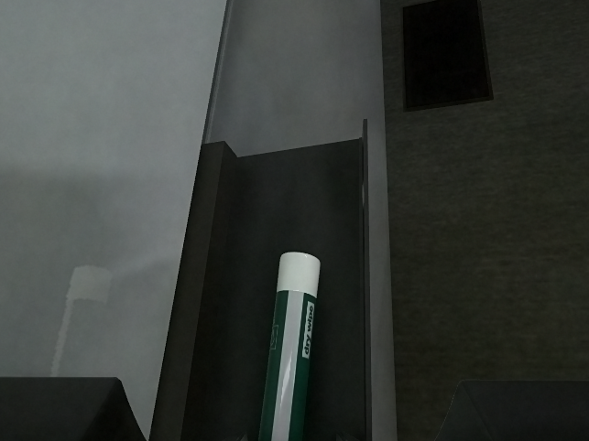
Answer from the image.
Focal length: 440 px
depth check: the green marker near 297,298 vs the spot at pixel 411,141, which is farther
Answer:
The spot at pixel 411,141.
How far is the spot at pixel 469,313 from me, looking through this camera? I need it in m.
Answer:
Approximately 1.006 m.
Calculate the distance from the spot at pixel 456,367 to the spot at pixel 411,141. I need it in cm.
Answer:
Approximately 62.8 cm.
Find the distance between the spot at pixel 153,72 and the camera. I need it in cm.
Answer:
Approximately 18.7 cm.
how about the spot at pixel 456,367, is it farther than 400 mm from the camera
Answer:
Yep.
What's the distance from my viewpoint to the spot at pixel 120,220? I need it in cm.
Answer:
Approximately 15.8 cm.
